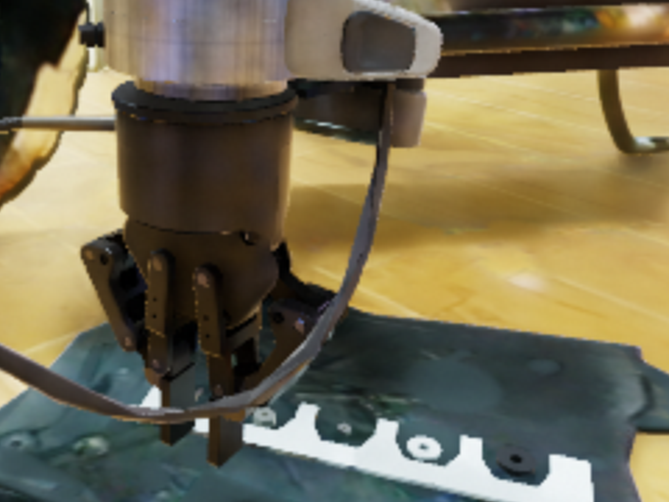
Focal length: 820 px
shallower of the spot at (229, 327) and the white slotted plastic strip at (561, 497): spot at (229, 327)
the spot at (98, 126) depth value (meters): 0.343
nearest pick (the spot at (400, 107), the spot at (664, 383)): spot at (400, 107)
